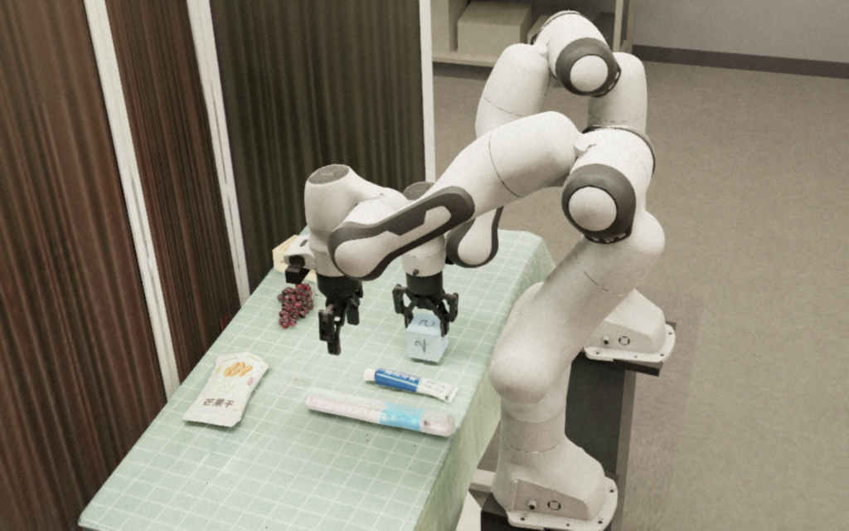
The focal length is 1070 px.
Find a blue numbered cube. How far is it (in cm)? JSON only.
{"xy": [426, 327], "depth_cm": 222.6}
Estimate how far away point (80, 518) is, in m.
1.912
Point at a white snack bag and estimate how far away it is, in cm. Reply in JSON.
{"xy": [220, 394], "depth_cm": 215.3}
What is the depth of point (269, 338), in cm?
234.7
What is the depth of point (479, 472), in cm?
299.7
